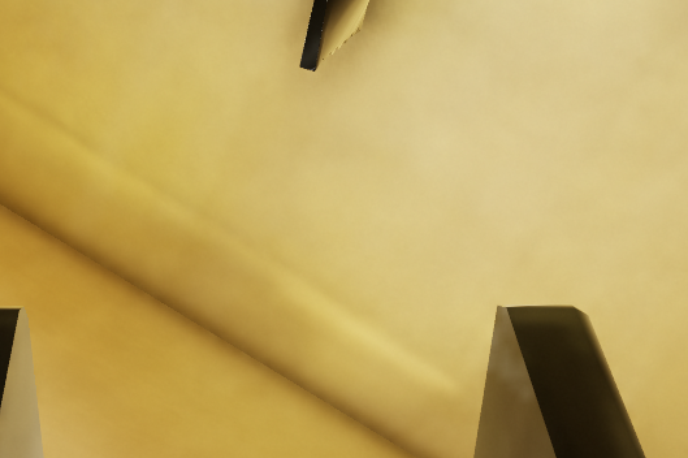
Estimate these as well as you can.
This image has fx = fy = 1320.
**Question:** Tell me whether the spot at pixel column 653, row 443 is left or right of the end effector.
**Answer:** right

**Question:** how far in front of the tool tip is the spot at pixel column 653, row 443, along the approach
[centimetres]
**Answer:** 8.7 centimetres

